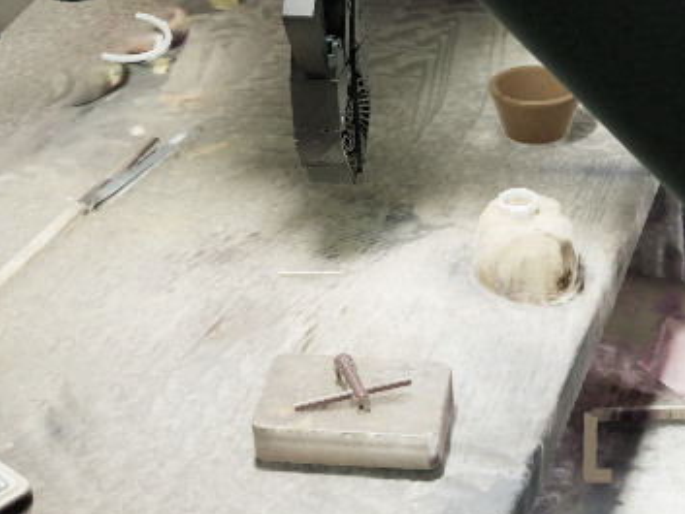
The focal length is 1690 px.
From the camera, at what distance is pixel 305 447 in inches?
29.89

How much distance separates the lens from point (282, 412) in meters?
0.77

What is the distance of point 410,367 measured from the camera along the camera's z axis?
79.3 centimetres

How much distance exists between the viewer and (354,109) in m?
0.90

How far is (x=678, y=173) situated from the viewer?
38.3cm

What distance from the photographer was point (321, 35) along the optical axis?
84.0cm

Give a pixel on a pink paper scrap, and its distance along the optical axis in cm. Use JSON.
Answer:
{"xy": [678, 367], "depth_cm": 100.8}

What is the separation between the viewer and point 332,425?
0.76m

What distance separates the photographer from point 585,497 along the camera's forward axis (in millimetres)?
910
